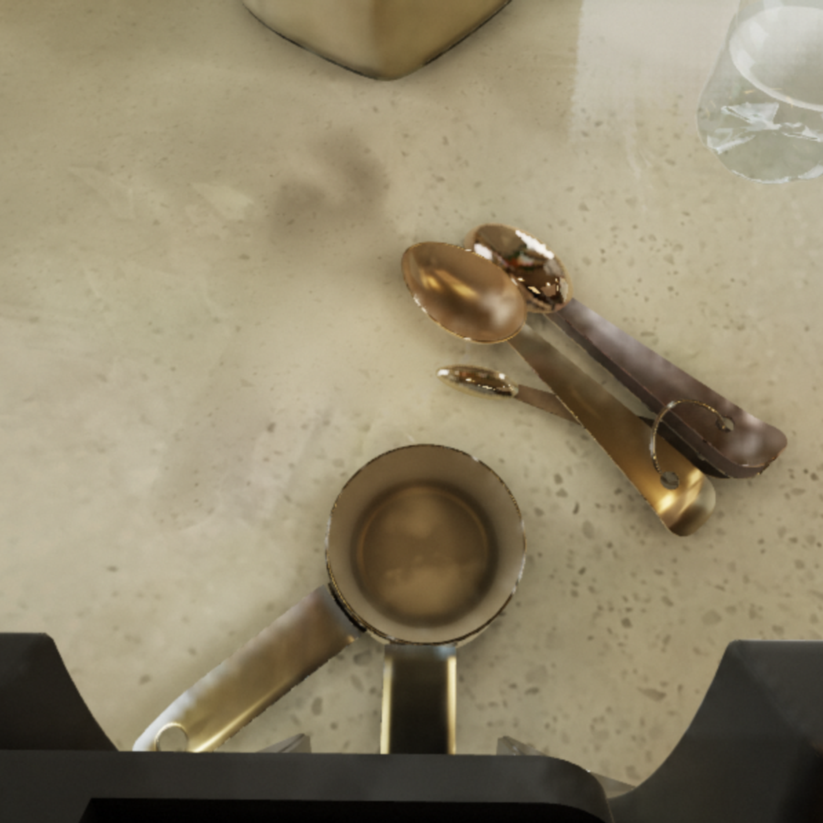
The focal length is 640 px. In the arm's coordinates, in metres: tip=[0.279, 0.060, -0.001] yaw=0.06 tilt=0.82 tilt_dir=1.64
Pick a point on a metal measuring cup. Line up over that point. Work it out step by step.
Metal measuring cup: pixel (313, 647)
Where the gripper would land: (404, 749)
Gap right in the picture ~ -0.025 m
Gap up in the picture ~ 0.025 m
Picture right, in the arm's axes = (cos(yaw), sin(yaw)) = (cos(0.06), sin(0.06)) = (0.998, 0.060)
Picture up, in the arm's axes = (-sin(yaw), cos(yaw)) = (-0.060, 0.998)
Move = gap right * picture right + gap up * picture up = -0.025 * (0.998, 0.060) + 0.025 * (-0.060, 0.998) = (-0.026, 0.023) m
Goal = tip + move = (0.279, 0.060) + (-0.026, 0.023) = (0.253, 0.083) m
Length of the move = sqrt((-0.026)**2 + 0.023**2) = 0.035 m
Lined up already (within 0.02 m)? 0.035 >= 0.02, so no
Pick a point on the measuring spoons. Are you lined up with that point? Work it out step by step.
Measuring spoons: pixel (473, 284)
Where the gripper would land: (404, 749)
Gap right in the picture ~ 0.025 m
Gap up in the picture ~ 0.158 m
Picture right, in the arm's axes = (cos(yaw), sin(yaw)) = (cos(0.06), sin(0.06)) = (0.998, 0.060)
Picture up, in the arm's axes = (-sin(yaw), cos(yaw)) = (-0.060, 0.998)
Move = gap right * picture right + gap up * picture up = 0.025 * (0.998, 0.060) + 0.158 * (-0.060, 0.998) = (0.015, 0.159) m
Goal = tip + move = (0.279, 0.060) + (0.015, 0.159) = (0.294, 0.219) m
Length of the move = sqrt(0.015**2 + 0.159**2) = 0.160 m
Lined up (within 0.02 m)? 0.160 >= 0.02, so no
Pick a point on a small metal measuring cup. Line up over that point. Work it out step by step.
Small metal measuring cup: pixel (390, 564)
Where the gripper would land: (404, 749)
Gap right in the picture ~ -0.005 m
Gap up in the picture ~ 0.051 m
Picture right, in the arm's axes = (cos(yaw), sin(yaw)) = (cos(0.06), sin(0.06)) = (0.998, 0.060)
Picture up, in the arm's axes = (-sin(yaw), cos(yaw)) = (-0.060, 0.998)
Move = gap right * picture right + gap up * picture up = -0.005 * (0.998, 0.060) + 0.051 * (-0.060, 0.998) = (-0.008, 0.051) m
Goal = tip + move = (0.279, 0.060) + (-0.008, 0.051) = (0.271, 0.111) m
Length of the move = sqrt((-0.008)**2 + 0.051**2) = 0.052 m
Lined up already (within 0.02 m)? 0.052 >= 0.02, so no
